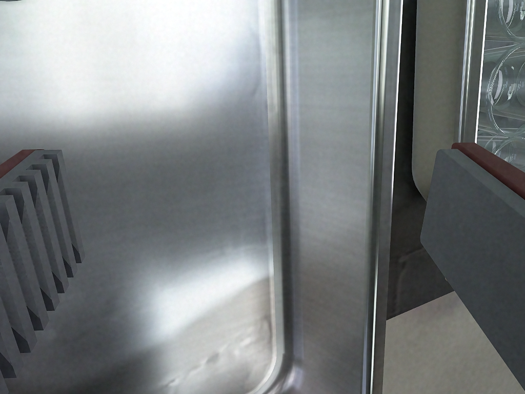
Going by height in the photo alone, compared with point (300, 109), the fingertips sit lower.
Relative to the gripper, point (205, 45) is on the left.
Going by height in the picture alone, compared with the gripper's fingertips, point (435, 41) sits higher.
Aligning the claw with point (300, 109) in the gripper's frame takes 3.1cm right and 2.9cm down.
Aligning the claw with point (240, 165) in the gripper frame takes 0.3cm left and 5.8cm down.
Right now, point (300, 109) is 17.4cm from the gripper tips.
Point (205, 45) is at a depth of 21.1cm.
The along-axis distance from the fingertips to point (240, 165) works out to 15.6cm.
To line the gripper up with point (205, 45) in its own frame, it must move 0.6cm up.
